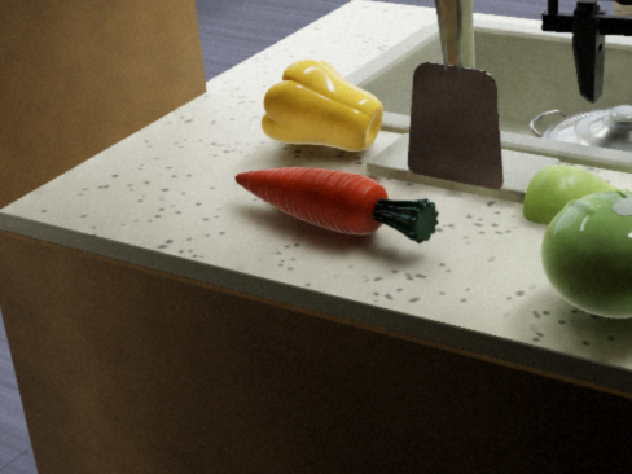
- What's the camera's distance to the silver pot located at (x=547, y=135)? Use cm. Round it.
- 79 centimeters
- What's the depth to the spatula? Use cm. Round it.
- 55 centimeters
- What's the z-distance of the yellow bell pepper from the camera? Use cm. Round it.
- 72 centimeters
- Is the yellow bell pepper more than 10 centimeters wide, edge to edge?
- no
